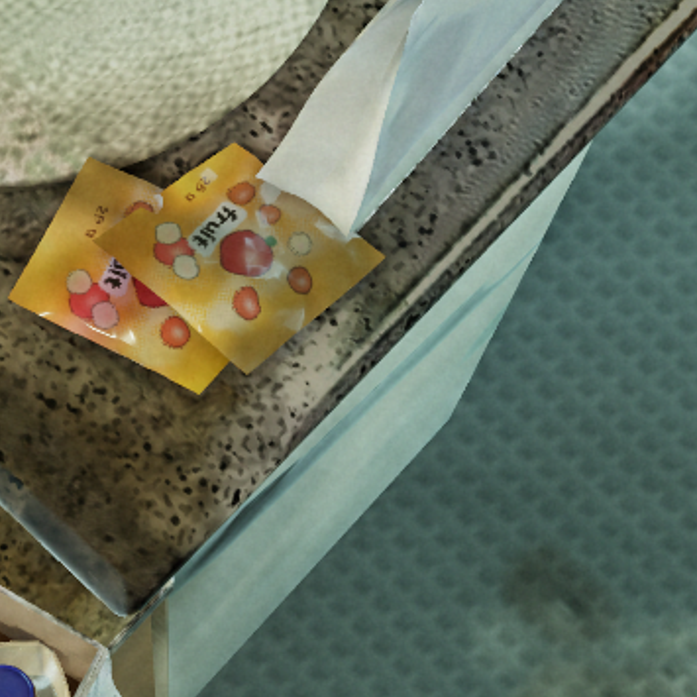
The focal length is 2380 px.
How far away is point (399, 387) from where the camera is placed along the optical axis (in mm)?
1586

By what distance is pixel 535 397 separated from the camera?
2205 millimetres

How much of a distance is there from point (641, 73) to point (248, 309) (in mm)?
256

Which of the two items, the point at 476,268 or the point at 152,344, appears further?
the point at 476,268

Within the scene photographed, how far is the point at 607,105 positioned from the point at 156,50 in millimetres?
240

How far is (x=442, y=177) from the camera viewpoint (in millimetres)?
1233

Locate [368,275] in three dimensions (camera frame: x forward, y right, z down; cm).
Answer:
(121.7, 1.0, -3.7)

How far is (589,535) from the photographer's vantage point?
217.6 cm

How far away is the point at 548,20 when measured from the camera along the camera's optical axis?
4.133ft

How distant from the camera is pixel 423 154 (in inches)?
48.21

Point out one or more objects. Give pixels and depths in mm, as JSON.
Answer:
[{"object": "white paper bag", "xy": [336, 161], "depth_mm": 1195}, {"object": "snack packet", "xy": [258, 271], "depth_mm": 1183}]

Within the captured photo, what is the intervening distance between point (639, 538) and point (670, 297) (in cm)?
23.3

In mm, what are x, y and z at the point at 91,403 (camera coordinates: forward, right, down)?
(1190, -129, 27)

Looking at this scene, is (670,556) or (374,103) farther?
(670,556)

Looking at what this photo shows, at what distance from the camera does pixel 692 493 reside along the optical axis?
2.19m

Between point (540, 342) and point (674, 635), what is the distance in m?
0.29

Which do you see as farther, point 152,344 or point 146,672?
point 146,672

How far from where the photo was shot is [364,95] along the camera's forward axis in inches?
42.80
